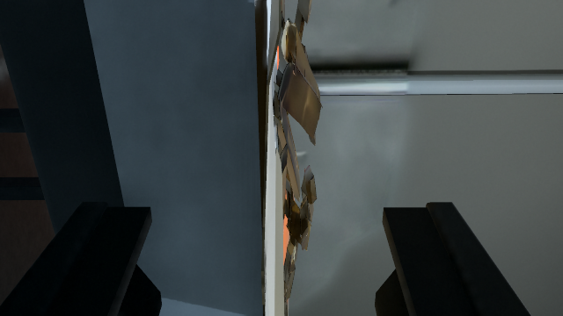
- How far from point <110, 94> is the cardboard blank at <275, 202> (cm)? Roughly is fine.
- 8 cm
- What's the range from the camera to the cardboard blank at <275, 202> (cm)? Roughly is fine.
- 18 cm
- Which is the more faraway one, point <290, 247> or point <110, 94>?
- point <290, 247>
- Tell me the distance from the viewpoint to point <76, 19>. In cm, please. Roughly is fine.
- 15 cm
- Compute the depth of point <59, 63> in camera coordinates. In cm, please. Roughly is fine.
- 15 cm
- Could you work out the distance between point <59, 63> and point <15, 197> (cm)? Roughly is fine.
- 131 cm
